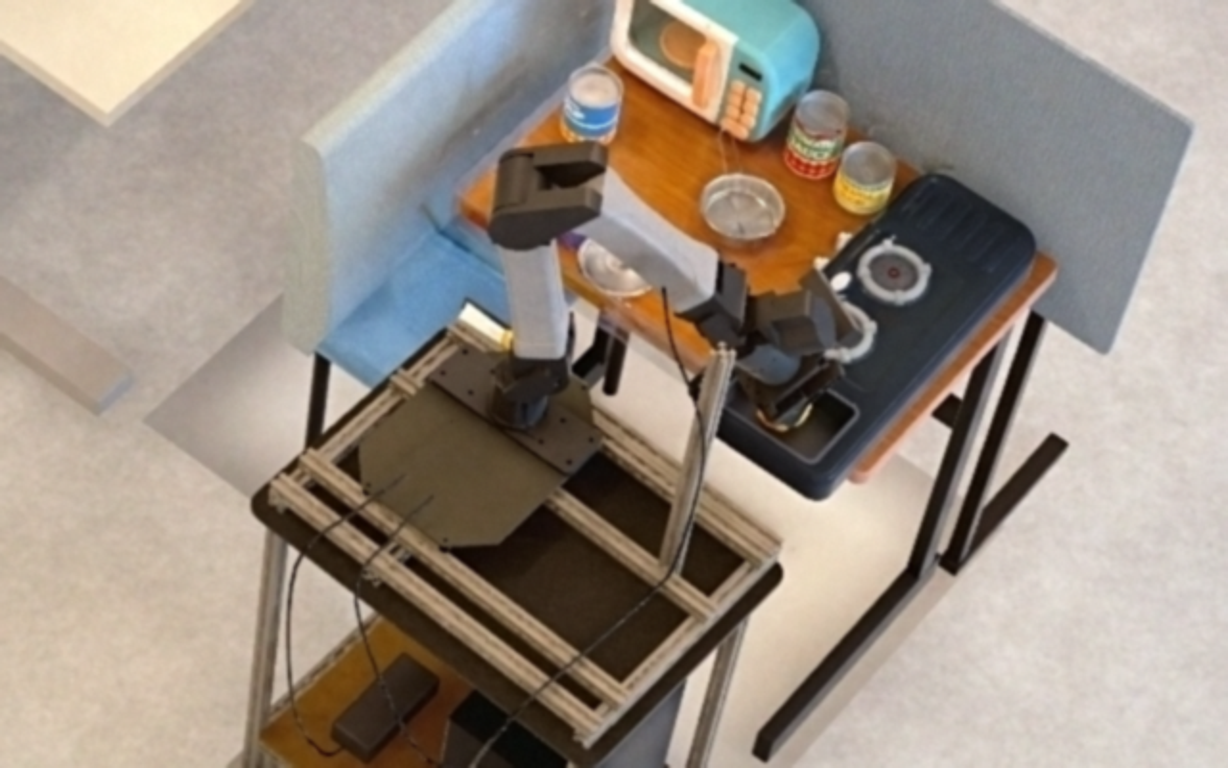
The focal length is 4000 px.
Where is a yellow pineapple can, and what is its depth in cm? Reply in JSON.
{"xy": [854, 173], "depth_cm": 469.4}
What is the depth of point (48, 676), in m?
5.01
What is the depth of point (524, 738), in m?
4.49
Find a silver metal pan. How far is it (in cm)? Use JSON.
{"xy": [747, 206], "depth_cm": 470.6}
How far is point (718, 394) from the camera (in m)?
4.13
